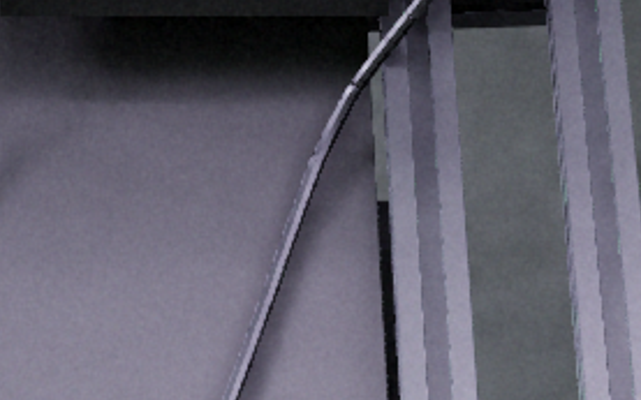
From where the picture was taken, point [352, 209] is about 2.25 meters away.
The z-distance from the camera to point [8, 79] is 2.31 meters.
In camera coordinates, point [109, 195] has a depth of 2.26 meters.
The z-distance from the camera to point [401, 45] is 2.28 meters.
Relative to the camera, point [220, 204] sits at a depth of 2.25 meters.
